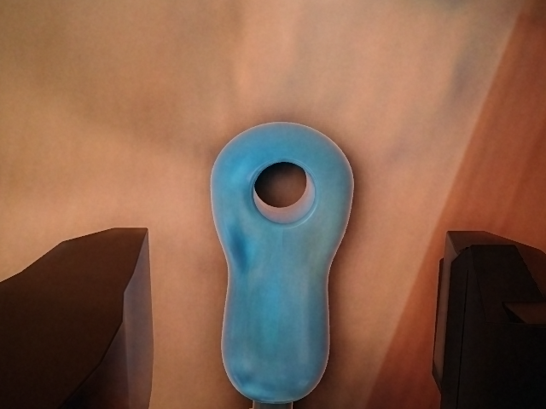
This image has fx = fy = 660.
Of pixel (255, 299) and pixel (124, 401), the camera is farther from pixel (255, 299).
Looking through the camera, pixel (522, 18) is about 11.2 cm away.
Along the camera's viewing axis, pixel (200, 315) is 12.4 cm out.
